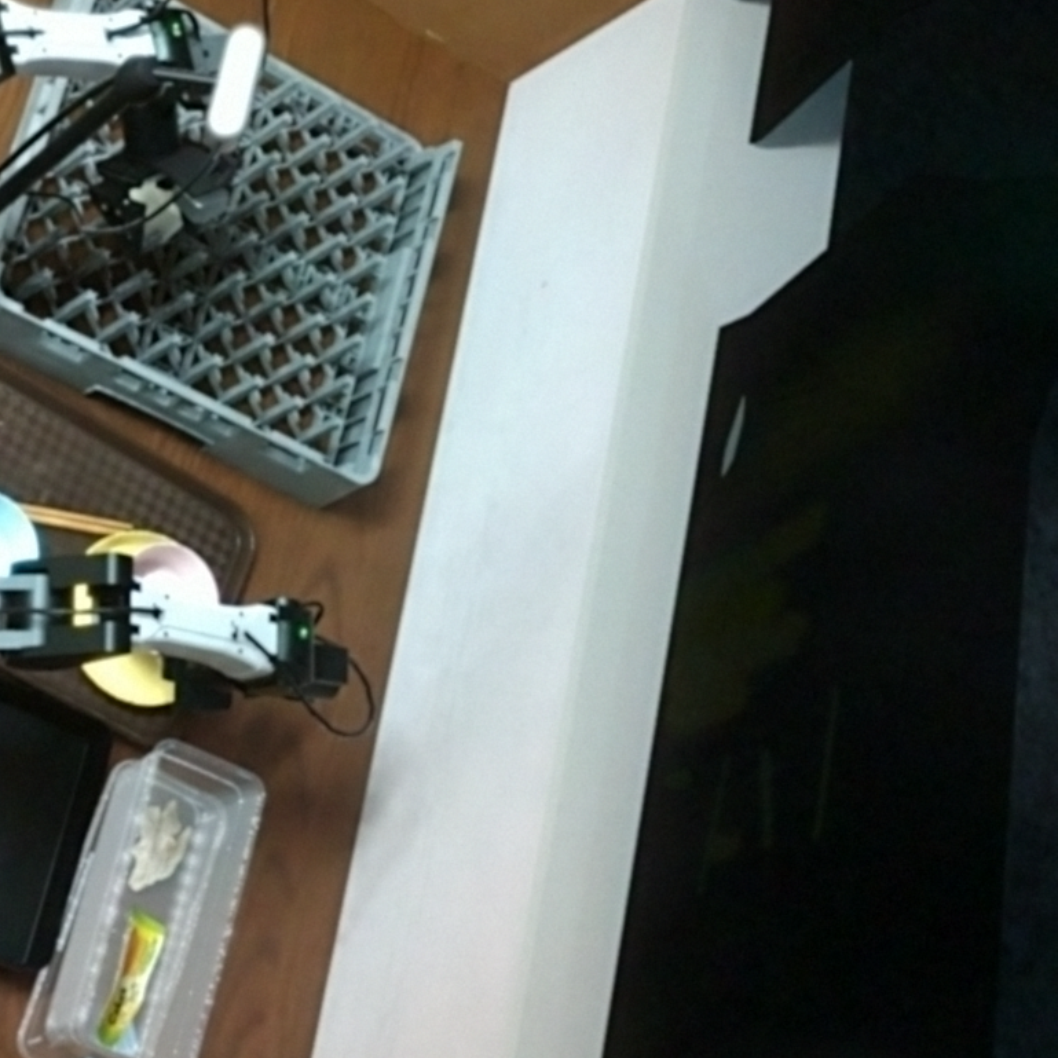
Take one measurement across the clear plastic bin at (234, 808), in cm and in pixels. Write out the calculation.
Actual span ~ 15.5 cm
Edges: (83, 888), (231, 931)
Apparent span = sqrt((231 - 83)**2 + (931 - 888)**2) = 154 px
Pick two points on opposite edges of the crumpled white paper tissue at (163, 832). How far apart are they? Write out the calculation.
Actual span ~ 8.8 cm
Edges: (149, 884), (173, 801)
Apparent span = sqrt((173 - 149)**2 + (884 - 801)**2) = 86 px
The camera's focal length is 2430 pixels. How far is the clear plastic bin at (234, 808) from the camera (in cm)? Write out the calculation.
Depth = focal length * actual span / apparent span = 2430 * 15.5 / 154 = 244.6 cm
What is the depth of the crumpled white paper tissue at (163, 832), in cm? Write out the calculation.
Depth = focal length * actual span / apparent span = 2430 * 8.8 / 86 = 248.7 cm
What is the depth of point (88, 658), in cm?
216.4
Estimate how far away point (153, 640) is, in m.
2.178
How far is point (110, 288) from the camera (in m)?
2.654
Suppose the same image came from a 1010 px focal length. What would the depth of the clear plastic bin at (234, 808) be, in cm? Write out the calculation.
Depth = focal length * actual span / apparent span = 1010 * 15.5 / 154 = 101.7 cm
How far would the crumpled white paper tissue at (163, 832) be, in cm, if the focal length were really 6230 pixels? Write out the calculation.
Depth = focal length * actual span / apparent span = 6230 * 8.8 / 86 = 637.5 cm
